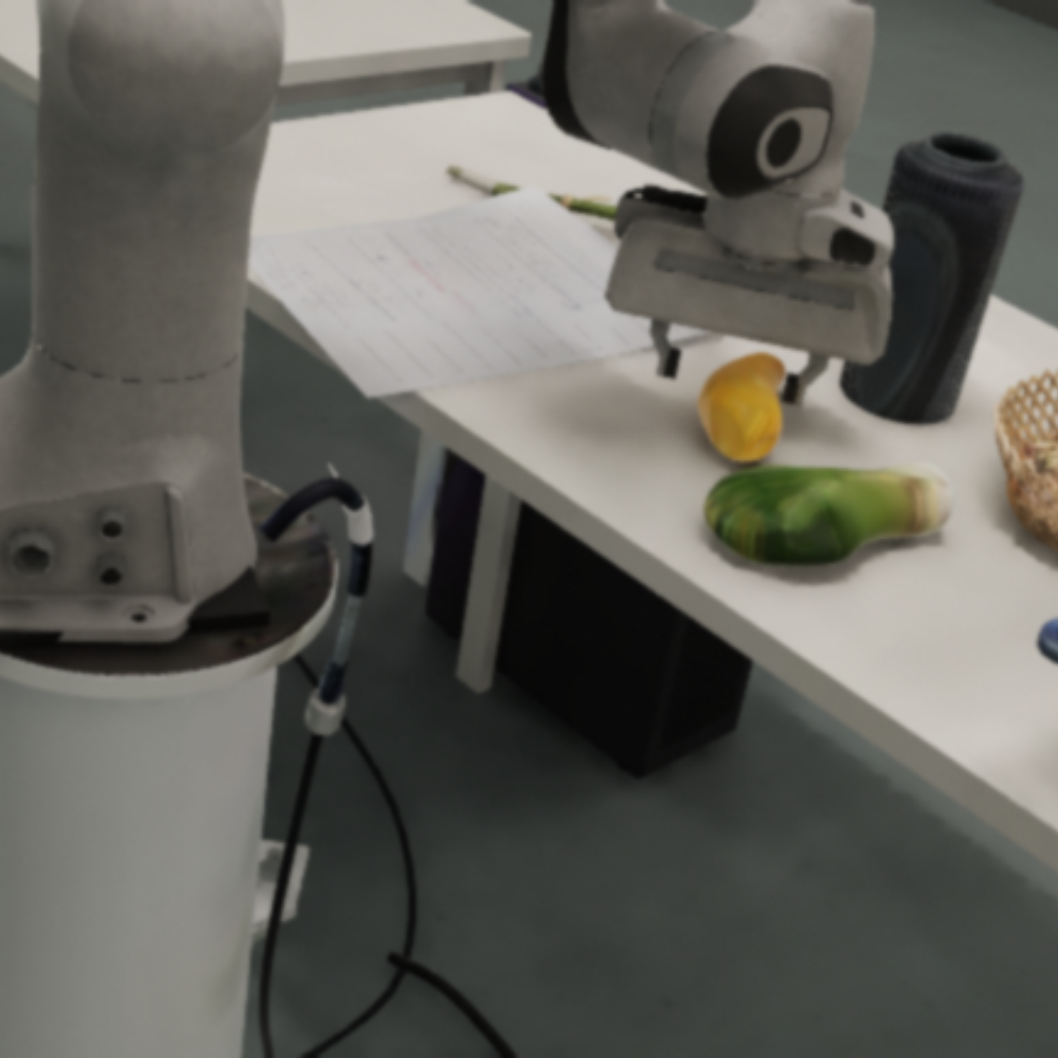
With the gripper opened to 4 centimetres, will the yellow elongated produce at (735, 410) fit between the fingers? no
